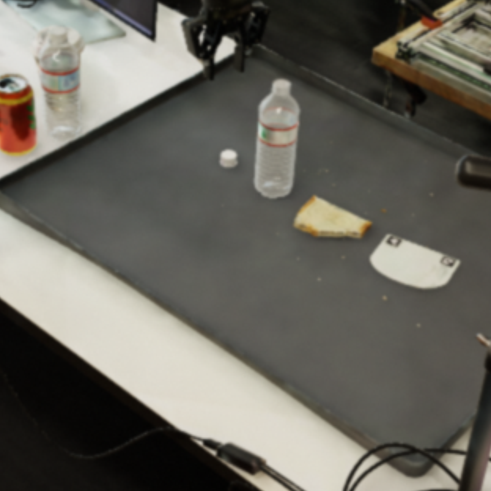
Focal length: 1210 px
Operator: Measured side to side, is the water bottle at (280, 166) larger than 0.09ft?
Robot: Yes.
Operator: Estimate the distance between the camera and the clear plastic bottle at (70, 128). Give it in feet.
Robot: About 6.4ft.
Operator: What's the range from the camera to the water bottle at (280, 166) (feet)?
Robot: About 6.0ft.
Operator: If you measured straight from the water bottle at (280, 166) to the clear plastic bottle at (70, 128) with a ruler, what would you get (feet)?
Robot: About 1.2ft.
